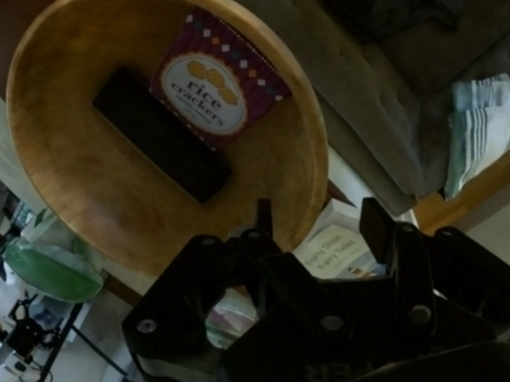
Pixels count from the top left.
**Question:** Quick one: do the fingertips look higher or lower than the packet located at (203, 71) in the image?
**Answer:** lower

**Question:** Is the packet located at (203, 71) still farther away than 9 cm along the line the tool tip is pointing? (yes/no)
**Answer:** no

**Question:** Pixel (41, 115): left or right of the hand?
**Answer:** left

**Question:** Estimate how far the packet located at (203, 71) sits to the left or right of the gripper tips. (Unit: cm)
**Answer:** 7.2 cm to the left

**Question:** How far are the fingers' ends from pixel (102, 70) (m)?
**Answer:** 0.244 m

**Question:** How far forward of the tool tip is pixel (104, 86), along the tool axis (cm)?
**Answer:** 12.1 cm

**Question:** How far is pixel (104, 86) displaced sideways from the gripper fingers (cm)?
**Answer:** 18.6 cm to the left

